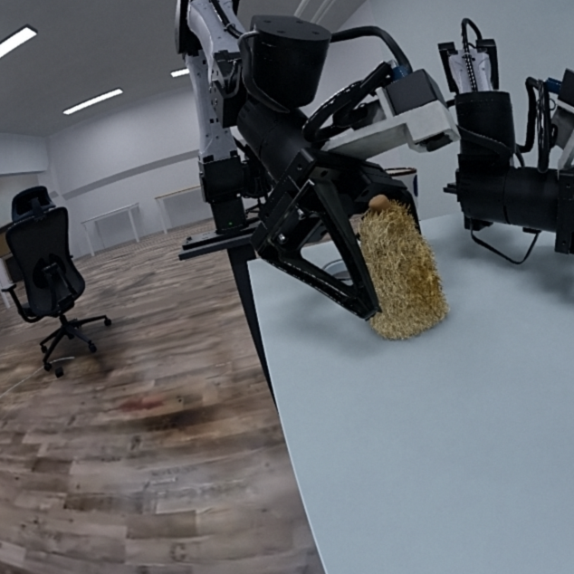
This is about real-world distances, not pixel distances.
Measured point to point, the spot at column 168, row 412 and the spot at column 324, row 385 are 1.30 m apart.
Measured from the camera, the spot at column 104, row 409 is 1.27 m away.
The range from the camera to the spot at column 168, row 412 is 1.23 m.
